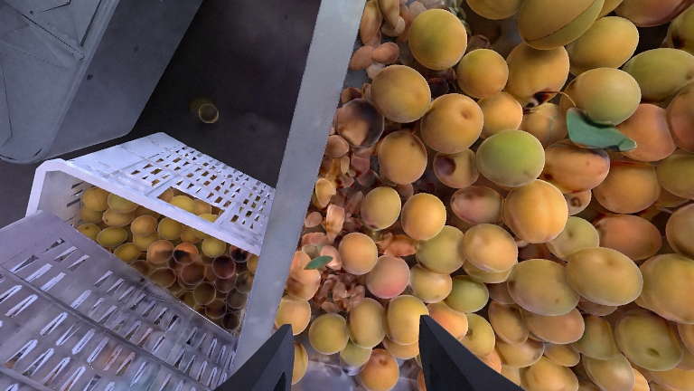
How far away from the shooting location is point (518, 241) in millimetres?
288

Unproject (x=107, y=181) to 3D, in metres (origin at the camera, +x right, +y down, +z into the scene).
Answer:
(-0.315, -0.018, 0.402)

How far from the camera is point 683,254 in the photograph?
205 millimetres

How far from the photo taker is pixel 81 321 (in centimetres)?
34.6

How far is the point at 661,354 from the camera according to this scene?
240 millimetres

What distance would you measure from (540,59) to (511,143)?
6.1 cm

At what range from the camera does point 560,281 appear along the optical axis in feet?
0.79

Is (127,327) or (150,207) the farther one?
(150,207)

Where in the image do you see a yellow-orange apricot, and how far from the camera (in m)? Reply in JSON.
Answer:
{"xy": [478, 71], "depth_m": 0.210}

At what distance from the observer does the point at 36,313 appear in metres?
0.32

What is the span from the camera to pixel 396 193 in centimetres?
25.7

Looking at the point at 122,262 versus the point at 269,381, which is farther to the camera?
the point at 122,262

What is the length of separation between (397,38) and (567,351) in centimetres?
34.3

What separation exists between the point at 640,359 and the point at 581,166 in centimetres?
17.5

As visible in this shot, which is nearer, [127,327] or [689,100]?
[689,100]

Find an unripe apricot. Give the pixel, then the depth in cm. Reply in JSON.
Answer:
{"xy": [518, 153], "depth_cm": 20.5}

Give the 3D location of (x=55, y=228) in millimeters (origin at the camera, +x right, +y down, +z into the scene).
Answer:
(-372, 42, 390)

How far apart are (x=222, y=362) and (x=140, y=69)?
45.9 cm

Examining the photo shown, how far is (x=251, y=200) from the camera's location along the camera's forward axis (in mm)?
588
